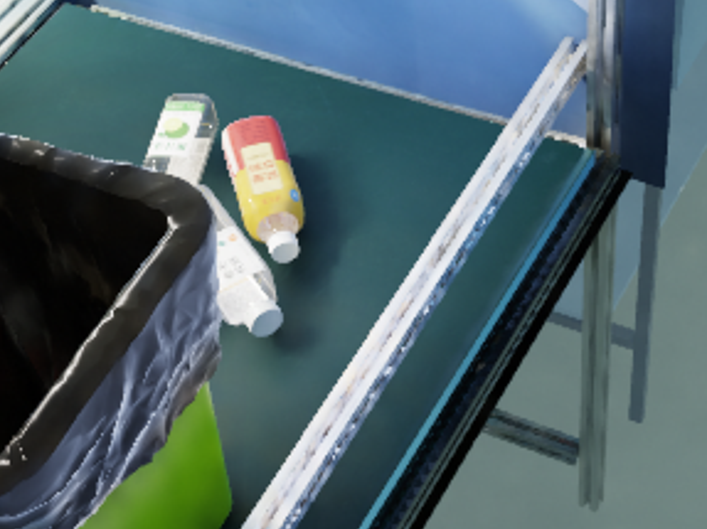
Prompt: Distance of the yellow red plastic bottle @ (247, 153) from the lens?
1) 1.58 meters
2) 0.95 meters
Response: 1

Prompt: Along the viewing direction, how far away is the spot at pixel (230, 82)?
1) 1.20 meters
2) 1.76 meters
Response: 2

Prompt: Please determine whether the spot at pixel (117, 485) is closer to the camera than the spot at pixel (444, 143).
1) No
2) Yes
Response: 2

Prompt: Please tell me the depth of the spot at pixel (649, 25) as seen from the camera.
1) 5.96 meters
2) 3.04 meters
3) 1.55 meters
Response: 3

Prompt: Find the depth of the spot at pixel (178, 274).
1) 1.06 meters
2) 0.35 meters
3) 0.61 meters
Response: 1

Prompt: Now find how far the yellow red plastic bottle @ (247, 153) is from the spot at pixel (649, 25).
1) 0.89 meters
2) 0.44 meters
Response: 2

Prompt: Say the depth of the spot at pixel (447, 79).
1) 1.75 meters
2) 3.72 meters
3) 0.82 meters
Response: 1

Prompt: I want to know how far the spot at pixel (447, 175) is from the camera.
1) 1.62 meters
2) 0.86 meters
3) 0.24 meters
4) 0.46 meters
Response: 1

